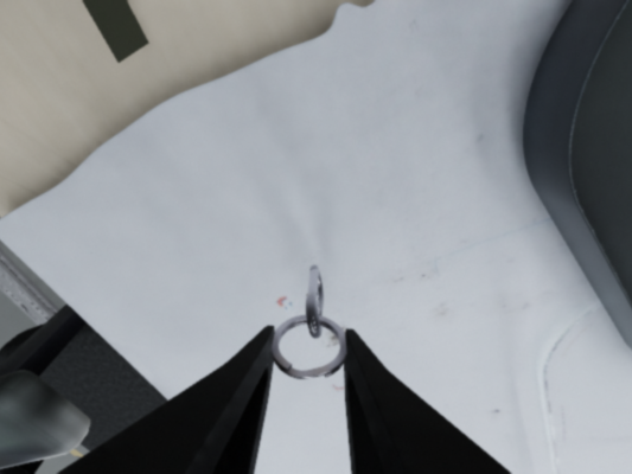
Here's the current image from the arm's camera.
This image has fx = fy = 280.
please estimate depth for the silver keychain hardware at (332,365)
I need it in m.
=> 0.098
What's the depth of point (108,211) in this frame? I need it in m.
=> 0.167
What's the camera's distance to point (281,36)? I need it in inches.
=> 5.6
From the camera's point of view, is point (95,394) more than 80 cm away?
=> no
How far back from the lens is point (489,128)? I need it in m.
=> 0.139
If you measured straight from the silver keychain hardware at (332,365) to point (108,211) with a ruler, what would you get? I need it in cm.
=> 15.8
